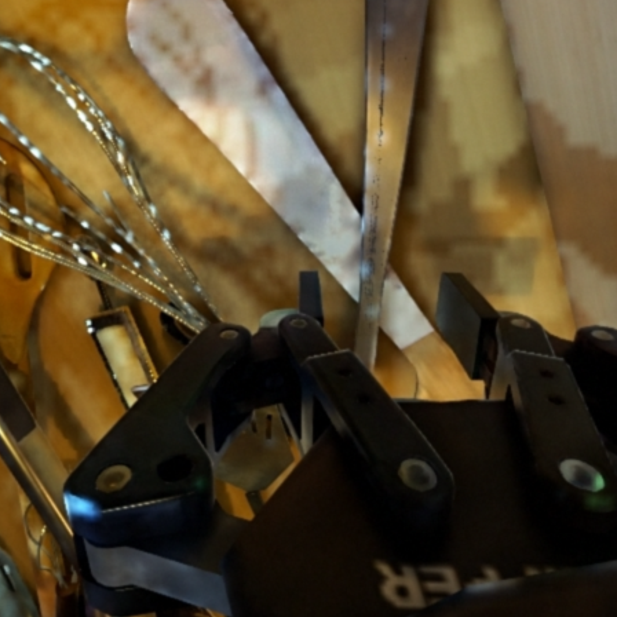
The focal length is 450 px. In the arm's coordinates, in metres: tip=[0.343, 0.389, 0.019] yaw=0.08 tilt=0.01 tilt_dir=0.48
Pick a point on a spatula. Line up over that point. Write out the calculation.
Spatula: at (201, 59)
Going straight down, the gripper lands at: (365, 269)
Gap right in the image ≈ -0.067 m
Gap up in the image ≈ 0.083 m
Image right, in the arm's axes = (cos(yaw), sin(yaw)) = (cos(0.08), sin(0.08)) = (0.997, 0.080)
Image up, in the arm's axes = (-sin(yaw), cos(yaw)) = (-0.080, 0.997)
Move = gap right * image right + gap up * image up = -0.067 * (0.997, 0.080) + 0.083 * (-0.080, 0.997) = (-0.073, 0.077) m
Goal = tip + move = (0.343, 0.389) + (-0.073, 0.077) = (0.270, 0.466) m
Length of the move = sqrt((-0.073)^2 + 0.077^2) = 0.106 m
Already lined up (within 0.02 m)? 0.106 >= 0.02, so no
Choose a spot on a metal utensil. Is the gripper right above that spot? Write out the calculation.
Metal utensil: at (397, 65)
Going straight down, the gripper lands at: (365, 269)
Gap right in the image ≈ 0.007 m
Gap up in the image ≈ 0.082 m
Image right, in the arm's axes = (cos(yaw), sin(yaw)) = (cos(0.08), sin(0.08)) = (0.997, 0.080)
Image up, in the arm's axes = (-sin(yaw), cos(yaw)) = (-0.080, 0.997)
Move = gap right * image right + gap up * image up = 0.007 * (0.997, 0.080) + 0.082 * (-0.080, 0.997) = (0.000, 0.082) m
Goal = tip + move = (0.343, 0.389) + (0.000, 0.082) = (0.343, 0.471) m
Length of the move = sqrt(0.000^2 + 0.082^2) = 0.082 m
Lined up (within 0.02 m)? 0.082 >= 0.02, so no
